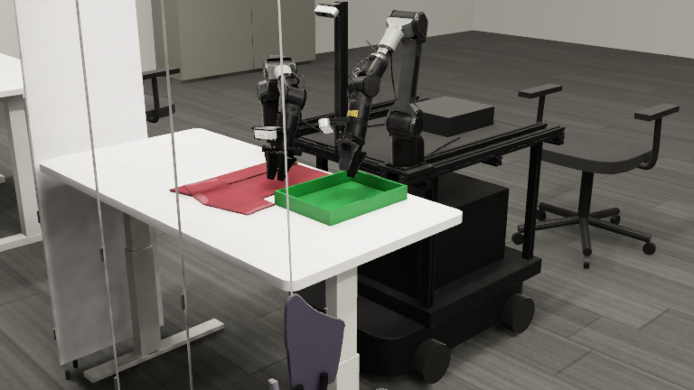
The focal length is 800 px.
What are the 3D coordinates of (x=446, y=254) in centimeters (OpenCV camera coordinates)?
(34.4, 20.4, 275.3)

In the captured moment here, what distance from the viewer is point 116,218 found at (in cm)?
272.4

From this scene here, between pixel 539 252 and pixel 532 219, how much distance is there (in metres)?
0.80

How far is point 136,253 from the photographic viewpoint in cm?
265.1

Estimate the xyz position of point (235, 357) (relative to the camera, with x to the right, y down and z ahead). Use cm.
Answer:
(-39.3, 57.4, 281.3)

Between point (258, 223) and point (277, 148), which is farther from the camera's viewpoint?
point (277, 148)

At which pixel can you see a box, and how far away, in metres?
[338,205], 2.096 metres

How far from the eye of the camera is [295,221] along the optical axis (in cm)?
199.8

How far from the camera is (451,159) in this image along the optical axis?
2419 mm

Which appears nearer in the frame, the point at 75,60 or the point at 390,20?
the point at 390,20

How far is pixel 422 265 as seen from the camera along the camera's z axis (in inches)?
102.19

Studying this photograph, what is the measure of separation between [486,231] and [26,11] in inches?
66.24

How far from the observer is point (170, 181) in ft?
7.54

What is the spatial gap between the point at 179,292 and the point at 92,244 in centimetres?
68.0

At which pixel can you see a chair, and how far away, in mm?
[313,328], 1653 mm

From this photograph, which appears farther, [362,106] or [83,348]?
[83,348]

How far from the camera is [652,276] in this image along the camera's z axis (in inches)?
135.64

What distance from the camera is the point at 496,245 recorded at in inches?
116.36

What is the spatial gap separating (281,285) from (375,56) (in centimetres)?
70.9
